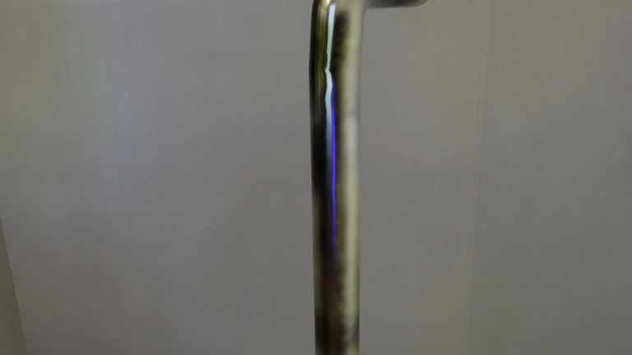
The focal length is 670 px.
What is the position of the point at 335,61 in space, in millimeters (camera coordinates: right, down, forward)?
(7, -40, 231)

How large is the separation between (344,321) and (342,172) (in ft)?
0.211

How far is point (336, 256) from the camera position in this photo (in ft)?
0.844

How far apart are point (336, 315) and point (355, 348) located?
0.065ft

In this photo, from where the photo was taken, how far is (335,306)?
0.265 m

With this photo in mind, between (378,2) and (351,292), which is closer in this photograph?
(378,2)

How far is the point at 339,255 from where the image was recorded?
0.844 ft

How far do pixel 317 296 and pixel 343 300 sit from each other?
0.011 metres

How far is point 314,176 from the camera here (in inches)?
9.86

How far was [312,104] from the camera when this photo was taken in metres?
0.241

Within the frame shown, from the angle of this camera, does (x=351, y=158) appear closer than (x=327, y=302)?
Yes

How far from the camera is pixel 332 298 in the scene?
0.866ft

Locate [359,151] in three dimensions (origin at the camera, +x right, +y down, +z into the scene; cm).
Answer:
(1.6, -1.0, 24.9)

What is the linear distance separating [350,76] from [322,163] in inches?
1.34

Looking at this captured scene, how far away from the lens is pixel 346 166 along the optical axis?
245 millimetres

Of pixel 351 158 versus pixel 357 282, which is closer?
pixel 351 158

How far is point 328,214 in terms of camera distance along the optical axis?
252mm

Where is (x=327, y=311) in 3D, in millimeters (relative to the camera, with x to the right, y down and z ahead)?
(4, 54, 267)

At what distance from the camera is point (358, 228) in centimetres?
25.9

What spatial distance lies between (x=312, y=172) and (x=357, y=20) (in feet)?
0.193

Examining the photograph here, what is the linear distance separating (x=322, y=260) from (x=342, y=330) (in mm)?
32
